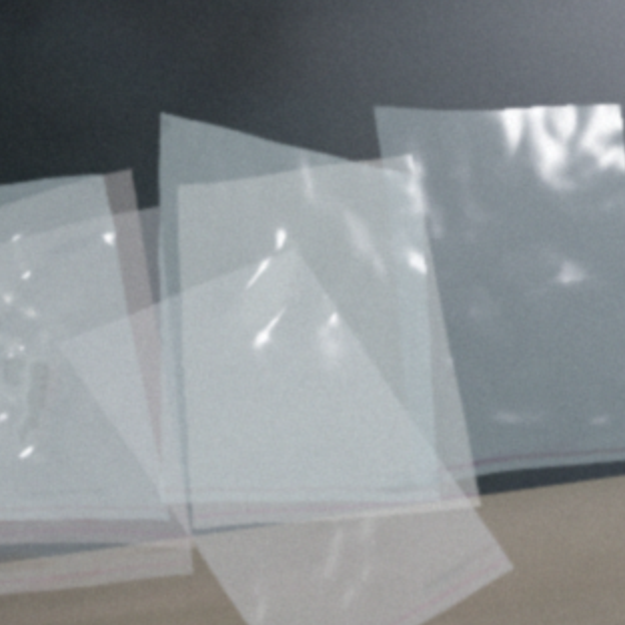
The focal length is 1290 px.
From the look of it, the empty clear zip bag at (117, 559) is 14 in from the camera.
Measured point to point, point (89, 137) and the empty clear zip bag at (117, 559) are 5 in apart.
Looking through the camera, point (595, 515) is about 14 in away.
Measured from the camera, point (539, 67) is 14 in away.
Point (619, 79) appears at a camera distance of 14 in.
Between point (619, 79) and point (229, 71), the distance is 4 in.
